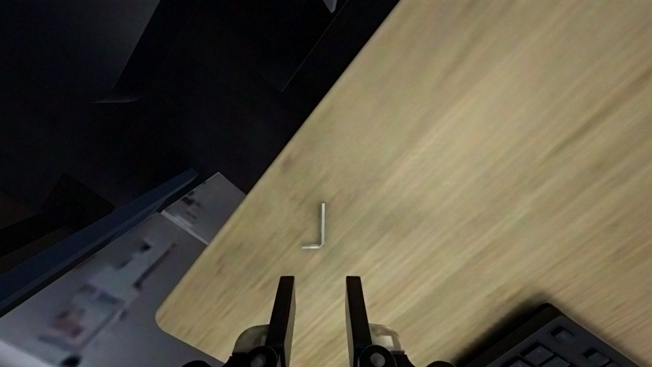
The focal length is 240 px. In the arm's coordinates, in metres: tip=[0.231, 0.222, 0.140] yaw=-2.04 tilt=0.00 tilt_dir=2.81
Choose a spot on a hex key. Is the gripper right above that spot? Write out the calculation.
Hex key: at (324, 220)
Going straight down, the gripper lands at: (322, 241)
Offset right in the image ~ 0.002 m
Offset up in the image ~ 0.016 m
Image right, in the arm's axes = (cos(yaw), sin(yaw)) = (cos(-2.04), sin(-2.04)) = (-0.452, -0.892)
Image up, in the arm's axes = (-sin(yaw), cos(yaw)) = (0.892, -0.452)
Move = offset right * image right + offset up * image up = 0.002 * (-0.452, -0.892) + 0.016 * (0.892, -0.452) = (0.013, -0.009) m
Goal = tip + move = (0.231, 0.222) + (0.013, -0.009) = (0.244, 0.213) m
Length of the move = sqrt(0.013**2 + (-0.009)**2) = 0.016 m
Lined up (within 0.02 m)? 0.016 < 0.02, so yes
